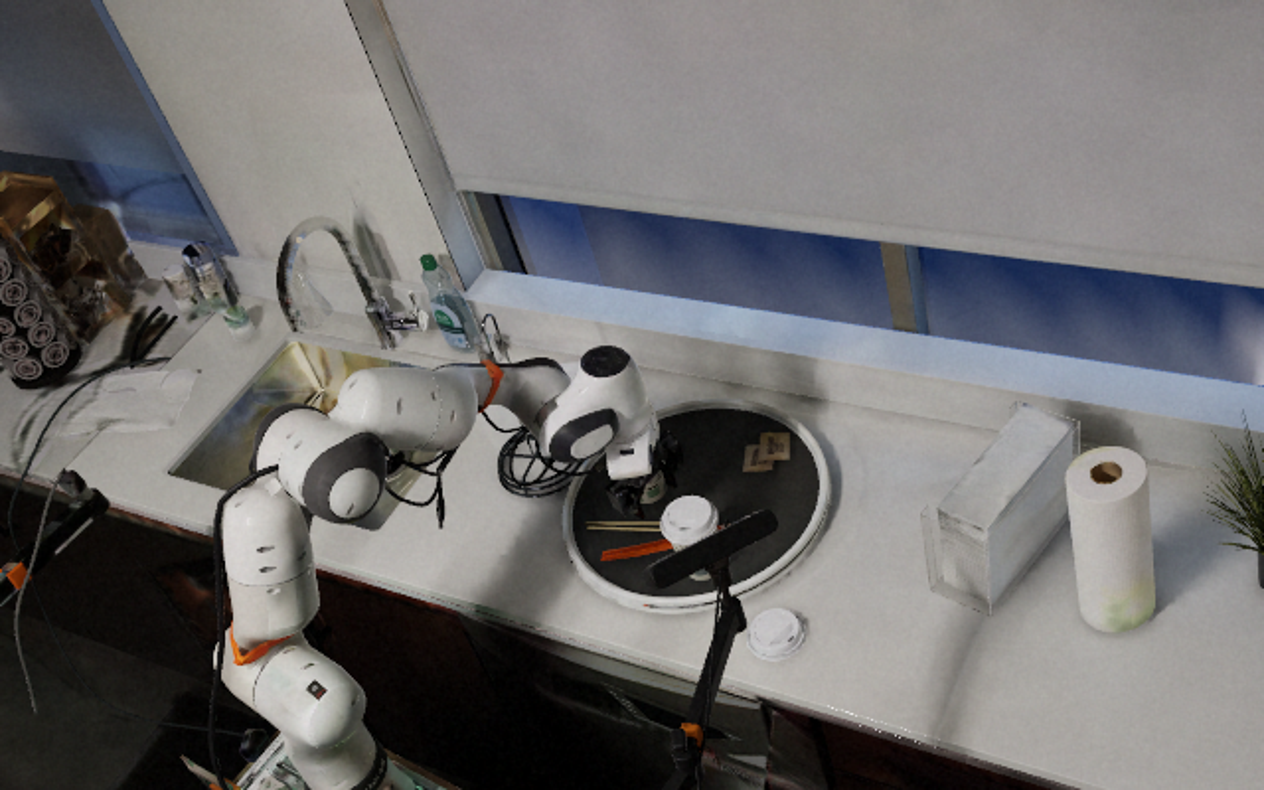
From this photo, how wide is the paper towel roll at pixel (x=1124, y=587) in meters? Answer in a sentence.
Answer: I'd put it at 0.1 metres.
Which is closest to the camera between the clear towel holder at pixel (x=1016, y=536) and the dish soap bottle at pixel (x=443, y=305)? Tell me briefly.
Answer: Closer: the clear towel holder
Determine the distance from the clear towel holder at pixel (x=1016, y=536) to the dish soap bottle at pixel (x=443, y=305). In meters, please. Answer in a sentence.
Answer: The distance is about 1.2 metres.
